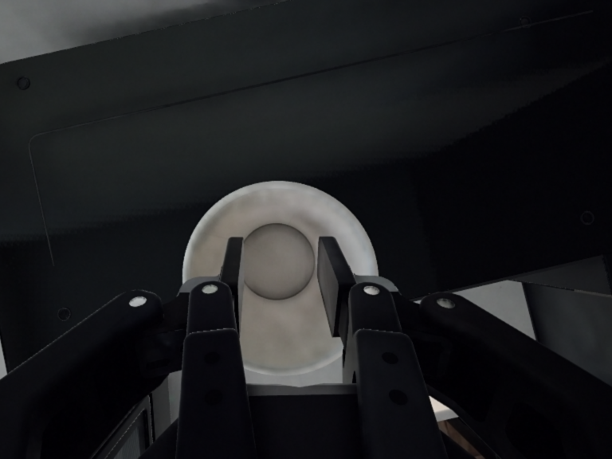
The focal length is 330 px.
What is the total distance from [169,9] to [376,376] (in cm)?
39.4

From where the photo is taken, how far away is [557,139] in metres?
0.306

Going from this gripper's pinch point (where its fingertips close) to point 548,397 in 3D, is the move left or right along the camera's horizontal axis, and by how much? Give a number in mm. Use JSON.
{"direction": "right", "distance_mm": 57}

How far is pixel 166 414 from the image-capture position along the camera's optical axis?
502 millimetres

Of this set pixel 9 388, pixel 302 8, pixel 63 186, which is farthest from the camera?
pixel 302 8

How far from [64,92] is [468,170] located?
1.131 feet

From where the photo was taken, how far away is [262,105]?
0.901 ft

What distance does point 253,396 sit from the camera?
64 mm

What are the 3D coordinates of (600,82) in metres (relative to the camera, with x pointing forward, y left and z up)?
(0.312, -0.246, 0.125)

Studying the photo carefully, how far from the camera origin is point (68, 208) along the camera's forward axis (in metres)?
0.251

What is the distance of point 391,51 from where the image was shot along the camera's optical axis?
29.0 cm

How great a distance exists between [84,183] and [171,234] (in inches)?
3.33

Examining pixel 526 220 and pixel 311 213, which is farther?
pixel 526 220

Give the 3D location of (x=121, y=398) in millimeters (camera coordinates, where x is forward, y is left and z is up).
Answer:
(82, 49, -45)

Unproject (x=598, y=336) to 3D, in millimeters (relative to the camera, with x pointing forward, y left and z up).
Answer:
(519, -406, -151)

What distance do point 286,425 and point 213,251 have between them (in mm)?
130

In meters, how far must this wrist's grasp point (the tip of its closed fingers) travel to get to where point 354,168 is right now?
0.163

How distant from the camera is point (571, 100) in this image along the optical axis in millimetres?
309

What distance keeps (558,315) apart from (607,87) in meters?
0.395

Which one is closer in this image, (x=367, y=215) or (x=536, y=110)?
(x=367, y=215)

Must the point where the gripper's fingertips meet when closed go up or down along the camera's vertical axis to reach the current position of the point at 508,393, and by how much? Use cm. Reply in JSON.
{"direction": "down", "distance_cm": 2.4}

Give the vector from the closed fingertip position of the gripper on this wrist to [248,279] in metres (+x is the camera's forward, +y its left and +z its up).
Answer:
(0.112, 0.035, -0.027)

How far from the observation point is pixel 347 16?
0.287 metres

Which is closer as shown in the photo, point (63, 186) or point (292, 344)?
point (292, 344)

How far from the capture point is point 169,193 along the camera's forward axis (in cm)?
26.2

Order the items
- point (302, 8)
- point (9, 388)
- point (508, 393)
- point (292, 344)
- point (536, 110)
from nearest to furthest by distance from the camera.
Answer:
point (9, 388)
point (508, 393)
point (292, 344)
point (302, 8)
point (536, 110)

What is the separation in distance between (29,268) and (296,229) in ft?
0.728
